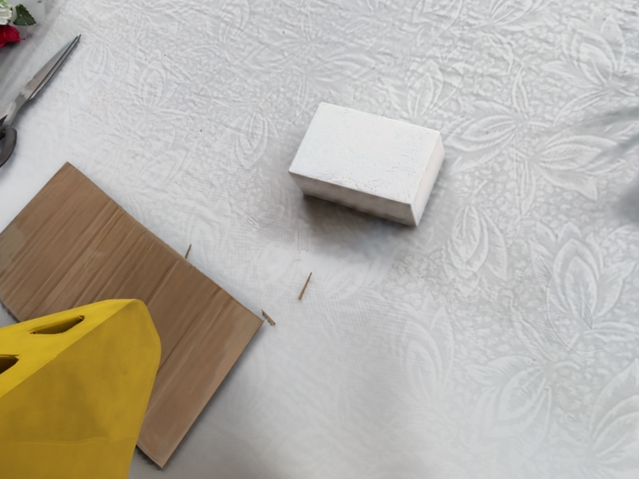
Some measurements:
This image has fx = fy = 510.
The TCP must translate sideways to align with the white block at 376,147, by 0.016 m to the left.
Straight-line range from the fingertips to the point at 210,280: 0.328 m.
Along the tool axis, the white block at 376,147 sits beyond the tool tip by 0.268 m.
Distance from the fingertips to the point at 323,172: 0.290 m.
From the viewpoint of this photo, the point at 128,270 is 0.402 m away.
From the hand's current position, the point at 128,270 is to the left.
